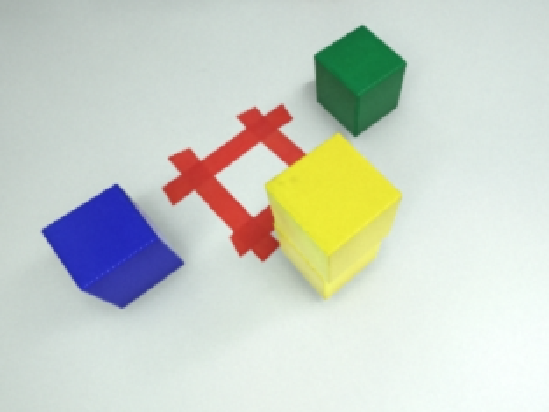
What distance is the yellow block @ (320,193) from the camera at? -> 19.7 centimeters
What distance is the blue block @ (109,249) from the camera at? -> 25.5 centimeters
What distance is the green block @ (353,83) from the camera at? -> 28.9 centimeters
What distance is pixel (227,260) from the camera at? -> 29.5 centimeters
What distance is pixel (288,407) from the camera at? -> 24.4 centimeters
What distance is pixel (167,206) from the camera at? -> 32.2 centimeters
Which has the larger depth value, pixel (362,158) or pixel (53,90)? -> Pixel (53,90)
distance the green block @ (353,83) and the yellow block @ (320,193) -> 12.7 centimeters
